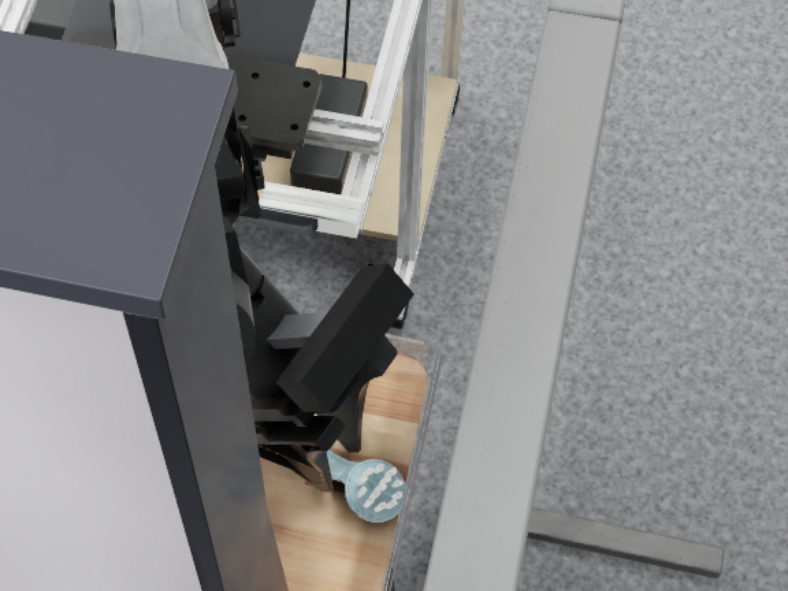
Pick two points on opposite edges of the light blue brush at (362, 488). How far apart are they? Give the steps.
True span ≈ 3.8 cm
Edges: (358, 516), (368, 460)
Span in the image = √((368 − 358)² + (516 − 460)²) = 57 px
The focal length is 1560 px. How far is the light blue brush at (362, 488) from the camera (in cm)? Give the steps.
Distance = focal length × true span ÷ span in the image = 1560 × 3.8 ÷ 57 = 104.0 cm
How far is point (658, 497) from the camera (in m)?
1.650
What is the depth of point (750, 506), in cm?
163.9
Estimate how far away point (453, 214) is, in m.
1.835
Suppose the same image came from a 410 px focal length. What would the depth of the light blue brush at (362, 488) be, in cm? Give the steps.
Distance = focal length × true span ÷ span in the image = 410 × 3.8 ÷ 57 = 27.3 cm
